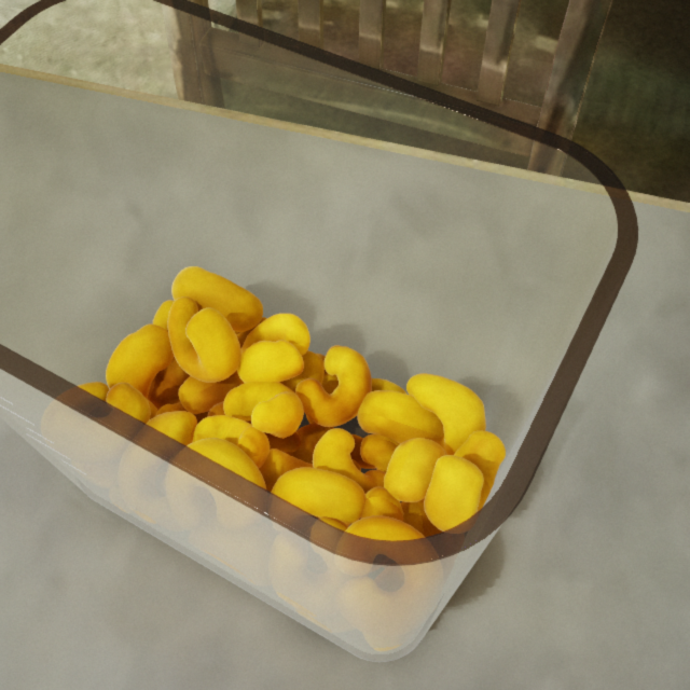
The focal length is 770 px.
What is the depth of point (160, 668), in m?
0.256
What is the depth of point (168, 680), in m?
0.254
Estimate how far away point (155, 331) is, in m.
0.288
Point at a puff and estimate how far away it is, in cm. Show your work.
Location: (202, 341)
Edge pixels: (181, 297), (222, 380)
Apparent size = √((222 − 181)² + (380 − 297)²) = 93 px
Physical size ≈ 3.3 cm
Distance = focal length × physical size / apparent size = 770 × 3.3 / 93 = 27.3 cm
